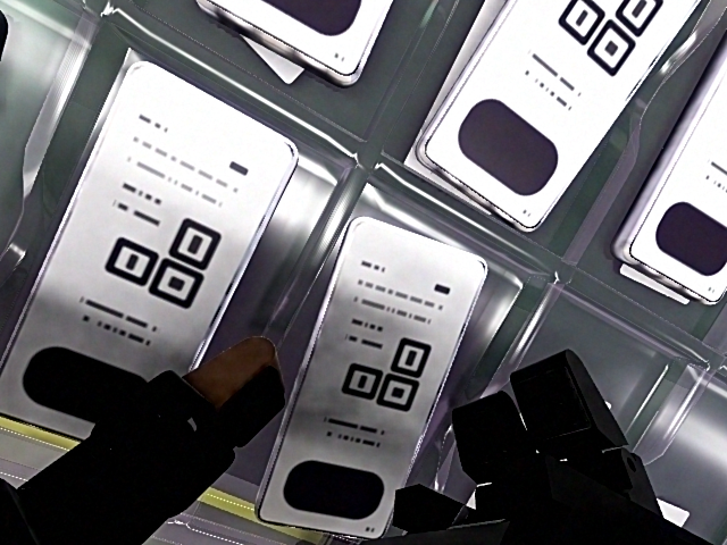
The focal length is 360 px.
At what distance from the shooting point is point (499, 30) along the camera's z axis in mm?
132

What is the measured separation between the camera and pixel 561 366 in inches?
4.85

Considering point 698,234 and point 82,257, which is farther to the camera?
point 698,234

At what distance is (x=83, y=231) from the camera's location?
0.417ft

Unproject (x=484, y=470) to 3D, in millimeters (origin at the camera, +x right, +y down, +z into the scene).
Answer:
(46, 75, 137)

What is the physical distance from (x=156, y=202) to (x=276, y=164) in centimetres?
4.5

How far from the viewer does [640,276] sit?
0.176 metres

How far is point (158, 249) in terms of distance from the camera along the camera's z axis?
132mm

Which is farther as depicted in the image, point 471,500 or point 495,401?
point 471,500

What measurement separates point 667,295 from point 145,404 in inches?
8.93

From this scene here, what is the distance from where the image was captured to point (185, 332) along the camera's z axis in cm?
13.8

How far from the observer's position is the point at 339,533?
163mm

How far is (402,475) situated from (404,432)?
0.021 meters

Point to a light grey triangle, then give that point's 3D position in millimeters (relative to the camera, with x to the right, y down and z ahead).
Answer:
(289, 72), at (-28, -75, 137)

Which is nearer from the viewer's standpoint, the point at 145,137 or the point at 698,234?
the point at 145,137

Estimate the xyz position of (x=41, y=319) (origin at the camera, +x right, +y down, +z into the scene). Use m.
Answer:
(-0.115, 0.017, 0.130)

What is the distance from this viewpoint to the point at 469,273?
15.2 cm

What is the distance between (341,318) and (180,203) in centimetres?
7.3
